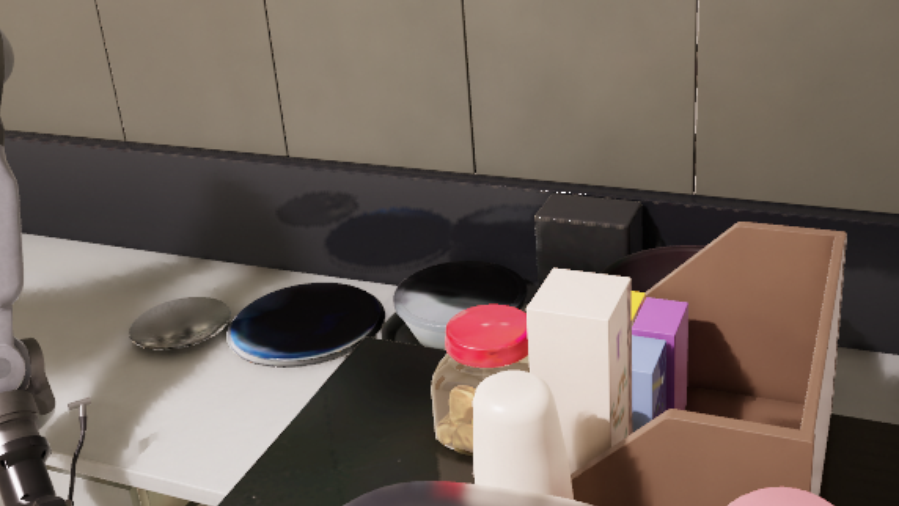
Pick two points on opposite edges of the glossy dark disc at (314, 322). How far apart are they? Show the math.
Physical span ≈ 21.7 cm
Edge pixels: (226, 338), (384, 311)
Apparent span = √((384 − 226)² + (338 − 311)²) = 160 px
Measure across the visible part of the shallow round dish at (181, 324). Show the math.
Physical span ≈ 13.8 cm
Edge pixels: (130, 335), (230, 310)
Apparent span = √((230 − 130)² + (335 − 310)²) = 103 px
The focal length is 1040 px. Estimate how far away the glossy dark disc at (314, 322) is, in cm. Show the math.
Depth = focal length × physical span ÷ apparent span = 1040 × 21.7 ÷ 160 = 141.1 cm
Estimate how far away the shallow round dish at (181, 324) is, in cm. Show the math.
Depth = focal length × physical span ÷ apparent span = 1040 × 13.8 ÷ 103 = 139.3 cm
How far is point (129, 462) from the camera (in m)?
1.194
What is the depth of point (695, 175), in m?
1.315
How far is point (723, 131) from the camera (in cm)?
127.6
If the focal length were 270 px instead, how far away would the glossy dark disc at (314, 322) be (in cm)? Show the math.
Depth = focal length × physical span ÷ apparent span = 270 × 21.7 ÷ 160 = 36.6 cm
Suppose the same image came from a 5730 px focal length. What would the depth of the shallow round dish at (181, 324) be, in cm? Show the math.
Depth = focal length × physical span ÷ apparent span = 5730 × 13.8 ÷ 103 = 767.7 cm
